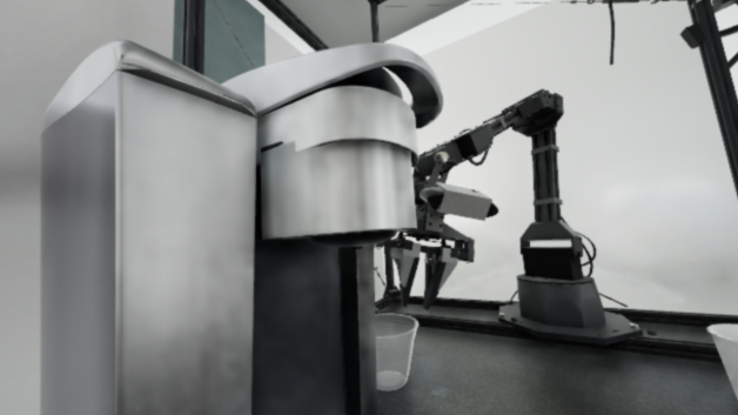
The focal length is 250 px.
Work out how far the point at (x=275, y=253) is from the camera's viewpoint. Reply in plain English. 7.6 inches or so.
Could you tell me how far apart the point at (x=215, y=229) and the point at (x=705, y=0) really are? Reply in plain English. That's roughly 35.9 inches.
Judging from the image, how far is the point at (x=676, y=313) from the point at (x=469, y=241)? Reply in plain English. Roughly 18.5 inches.
Seen from the camera, which is farther off, the point at (x=705, y=0) or the point at (x=141, y=185)? Reply in plain English. That would be the point at (x=705, y=0).
Tell me the distance from the viewpoint to the point at (x=469, y=241). Reply in plain English. 14.9 inches from the camera.
How far away does the point at (x=215, y=229) sit from the point where this was shot? Reply in plain English. 5.2 inches.
Determine the distance from the point at (x=275, y=253) to the point at (x=141, y=185). Reply in plain English. Looks like 3.9 inches.
